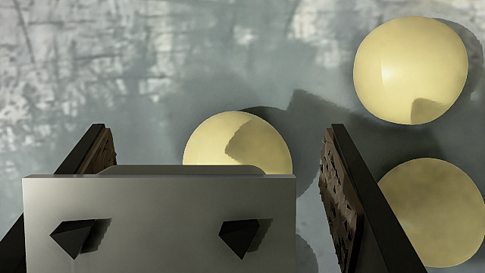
What would it take, sideways and vertically, for the arm to point at the dough ball at column 399, row 51, in centimeters?
Right 8.5 cm; up 1.3 cm.
The gripper needs to line up with point column 111, row 78; what side-to-side move does that take, in centimeters?
Left 6.8 cm.
In a straight line, how far is point column 61, row 161 from the fingertips, in centimeters?
Approx. 13.9 cm.
